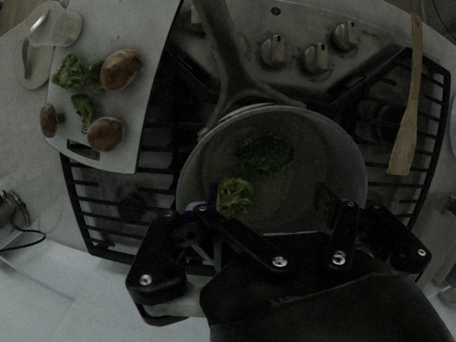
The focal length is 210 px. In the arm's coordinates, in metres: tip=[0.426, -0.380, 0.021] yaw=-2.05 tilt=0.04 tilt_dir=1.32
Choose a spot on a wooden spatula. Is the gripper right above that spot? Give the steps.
Wooden spatula: pixel (407, 142)
Going straight down, the gripper lands at: (259, 162)
Error right in the image ≈ 0.272 m
Error up in the image ≈ 0.025 m
Image right, in the arm's axes = (cos(yaw), sin(yaw)) = (cos(-2.05), sin(-2.05)) = (-0.461, -0.887)
Image up, in the arm's axes = (-sin(yaw), cos(yaw)) = (0.887, -0.461)
Move = error right × image right + error up × image up = 0.272 × (-0.461, -0.887) + 0.025 × (0.887, -0.461) = (-0.103, -0.253) m
Target = tip + move = (0.426, -0.380) + (-0.103, -0.253) = (0.323, -0.633) m
Distance to move = √((-0.103)² + (-0.253)²) = 0.273 m
Lined up (within 0.02 m)? 0.273 ≥ 0.02, so no
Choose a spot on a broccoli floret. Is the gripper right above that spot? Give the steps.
Broccoli floret: pixel (85, 103)
Going straight down, the gripper lands at: (259, 162)
Error right in the image ≈ -0.239 m
Error up in the image ≈ 0.080 m
Image right, in the arm's axes = (cos(yaw), sin(yaw)) = (cos(-2.05), sin(-2.05)) = (-0.461, -0.887)
Image up, in the arm's axes = (-sin(yaw), cos(yaw)) = (0.887, -0.461)
Move = error right × image right + error up × image up = -0.239 × (-0.461, -0.887) + 0.080 × (0.887, -0.461) = (0.181, 0.175) m
Target = tip + move = (0.426, -0.380) + (0.181, 0.175) = (0.607, -0.205) m
Distance to move = √(0.181² + 0.175²) = 0.252 m
Lined up (within 0.02 m)? 0.252 ≥ 0.02, so no
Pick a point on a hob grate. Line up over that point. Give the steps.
Hob grate: pixel (103, 251)
Going straight down, the gripper lands at: (259, 162)
Error right in the image ≈ -0.315 m
Error up in the image ≈ -0.230 m
Image right, in the arm's axes = (cos(yaw), sin(yaw)) = (cos(-2.05), sin(-2.05)) = (-0.461, -0.887)
Image up, in the arm's axes = (-sin(yaw), cos(yaw)) = (0.887, -0.461)
Move = error right × image right + error up × image up = -0.315 × (-0.461, -0.887) + (-0.230) × (0.887, -0.461) = (-0.059, 0.385) m
Target = tip + move = (0.426, -0.380) + (-0.059, 0.385) = (0.367, 0.005) m
Distance to move = √((-0.059)² + 0.385²) = 0.389 m
Lined up already (within 0.02 m)? 0.389 ≥ 0.02, so no
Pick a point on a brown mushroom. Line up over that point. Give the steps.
Brown mushroom: pixel (50, 116)
Going straight down, the gripper lands at: (259, 162)
Error right in the image ≈ -0.293 m
Error up in the image ≈ 0.071 m
Image right, in the arm's axes = (cos(yaw), sin(yaw)) = (cos(-2.05), sin(-2.05)) = (-0.461, -0.887)
Image up, in the arm's axes = (-sin(yaw), cos(yaw)) = (0.887, -0.461)
Move = error right × image right + error up × image up = -0.293 × (-0.461, -0.887) + 0.071 × (0.887, -0.461) = (0.198, 0.227) m
Target = tip + move = (0.426, -0.380) + (0.198, 0.227) = (0.624, -0.153) m
Distance to move = √(0.198² + 0.227²) = 0.301 m
Lined up already (within 0.02 m)? 0.301 ≥ 0.02, so no
